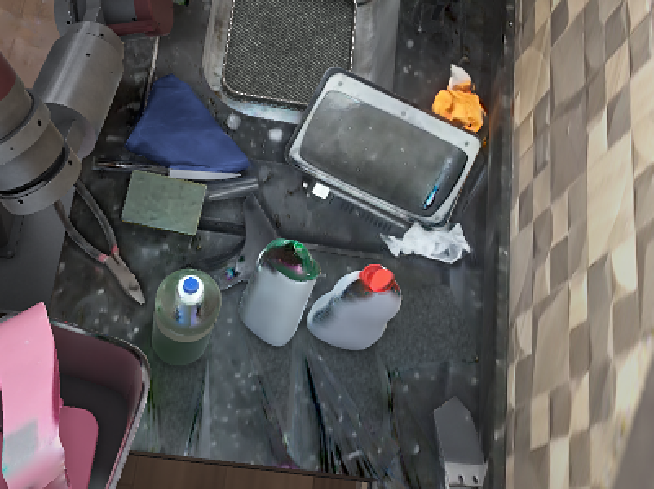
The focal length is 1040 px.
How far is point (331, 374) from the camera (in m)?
1.42
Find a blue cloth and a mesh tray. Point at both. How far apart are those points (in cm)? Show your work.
Blue cloth: pixel (183, 142), depth ≈ 150.6 cm
Mesh tray: pixel (269, 25), depth ≈ 186.4 cm
Difference across the image ≈ 22.8 cm
Depth difference = 186.4 - 150.6 = 35.8 cm
Distance = √(difference across the image² + depth difference²) = √(22.8² + 35.8²) = 42.4 cm
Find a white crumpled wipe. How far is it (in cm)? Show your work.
Location: (436, 248)
Edge pixels: (384, 242), (466, 242)
Size in pixels = 466 - 384 = 82 px
Real size ≈ 12.3 cm
Distance from the camera = focal length × real size / size in pixels = 1040 × 12.3 / 82 = 156.0 cm
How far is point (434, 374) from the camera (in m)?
1.45
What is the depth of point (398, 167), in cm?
155.0
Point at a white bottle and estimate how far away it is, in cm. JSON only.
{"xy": [366, 290], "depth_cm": 124.1}
